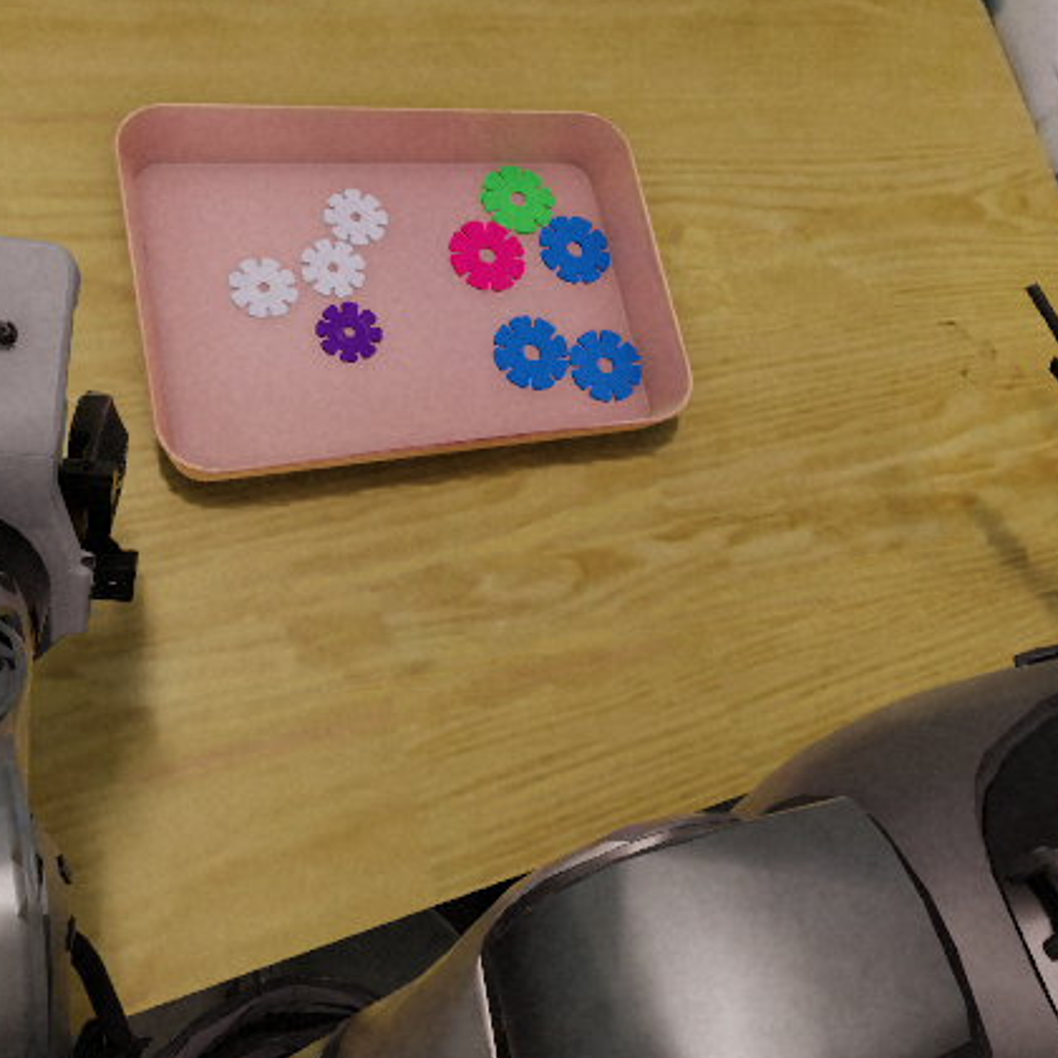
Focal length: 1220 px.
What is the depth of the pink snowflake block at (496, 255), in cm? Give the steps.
Physical size ≈ 4.0 cm
Opposite edges: (450, 255), (523, 255)
Apparent size = 523 - 450 = 73 px
Distance = focal length · physical size / apparent size = 1220 · 4.0 / 73 = 66.8 cm
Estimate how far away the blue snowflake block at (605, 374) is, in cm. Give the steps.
Physical size ≈ 4.2 cm
Opposite edges: (605, 329), (605, 403)
Apparent size = 403 - 329 = 74 px
Distance = focal length · physical size / apparent size = 1220 · 4.2 / 74 = 69.2 cm
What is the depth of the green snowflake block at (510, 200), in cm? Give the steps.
Physical size ≈ 4.2 cm
Opposite edges: (481, 200), (554, 200)
Apparent size = 554 - 481 = 73 px
Distance = focal length · physical size / apparent size = 1220 · 4.2 / 73 = 70.2 cm
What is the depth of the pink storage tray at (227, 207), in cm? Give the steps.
Physical size ≈ 26.2 cm
Opposite edges: (136, 298), (654, 235)
Apparent size = √((654 - 136)² + (298 - 235)²) = 522 px
Distance = focal length · physical size / apparent size = 1220 · 26.2 / 522 = 61.2 cm
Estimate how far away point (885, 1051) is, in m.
0.246
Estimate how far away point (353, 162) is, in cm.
64.0
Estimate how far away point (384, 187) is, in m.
0.644
